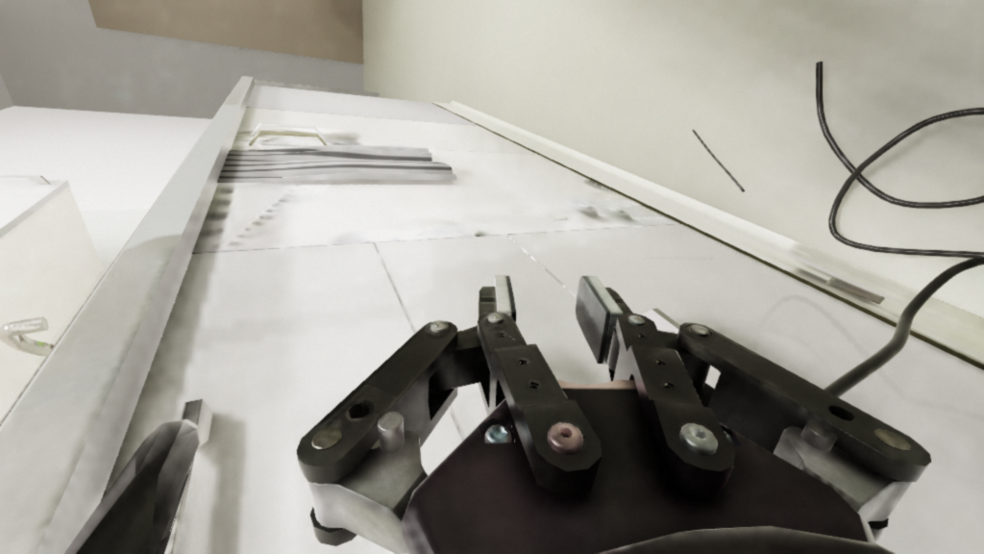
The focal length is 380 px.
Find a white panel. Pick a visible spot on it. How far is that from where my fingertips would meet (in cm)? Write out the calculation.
Where the fingertips would meet: pixel (542, 294), depth ≈ 17.1 cm
White panel: pixel (398, 212), depth ≈ 58.0 cm
Forward = object depth - fingertip depth = 58.0 - 17.1 = 40.9 cm
Right of the fingertips ≈ -16.6 cm
Down from the fingertips ≈ -10.7 cm
Distance = √(forward² + right² + down²) = √(40.9² + (-16.6)² + (-10.7)²) = 45.4 cm
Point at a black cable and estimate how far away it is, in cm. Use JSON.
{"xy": [871, 367], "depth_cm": 26.0}
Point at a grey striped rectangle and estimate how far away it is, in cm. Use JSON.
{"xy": [367, 161], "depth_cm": 74.4}
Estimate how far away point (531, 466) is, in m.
0.072
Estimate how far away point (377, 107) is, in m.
1.515
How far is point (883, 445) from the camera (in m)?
0.079
